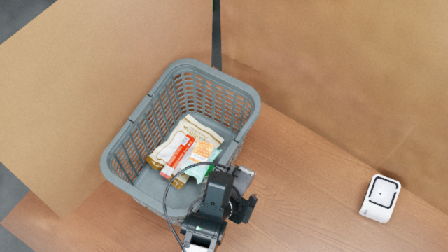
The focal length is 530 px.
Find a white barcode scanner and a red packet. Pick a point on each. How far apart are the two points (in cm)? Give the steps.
White barcode scanner: pixel (376, 204), depth ≈ 154.4 cm
Red packet: pixel (185, 143), depth ≈ 163.6 cm
Gap in the image plane ≈ 59.6 cm
Depth gap = 163.6 − 154.4 = 9.2 cm
Total distance = √(gap in the image plane² + depth gap²) = √(59.6² + 9.2²) = 60.3 cm
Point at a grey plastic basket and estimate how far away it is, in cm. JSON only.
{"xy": [148, 192], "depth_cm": 160.0}
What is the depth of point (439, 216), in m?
1.593
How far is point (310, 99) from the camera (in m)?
1.605
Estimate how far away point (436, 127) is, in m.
1.349
